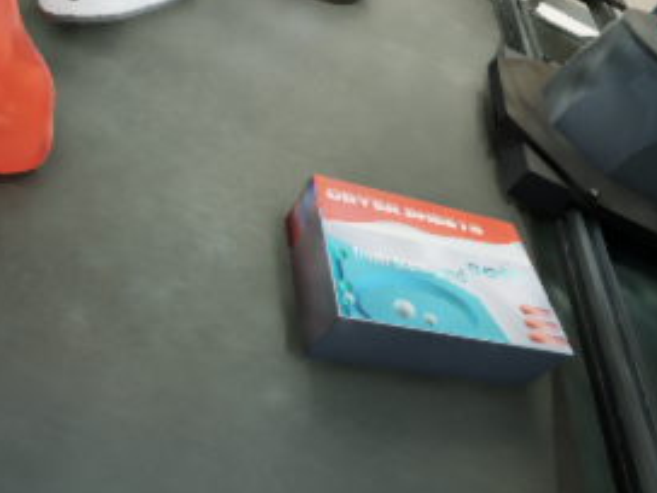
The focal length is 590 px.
- Find the distance between the point at (653, 54) and the camera.
[A] 9.2 inches [B] 15.6 inches [C] 26.6 inches [D] 45.3 inches
- B
- Find the distance between the point at (160, 151) and the camera.
[A] 7.2 inches [B] 11.4 inches
- B
- Find the distance between the point at (249, 312) and the camera.
[A] 9.9 inches [B] 4.7 inches
- A
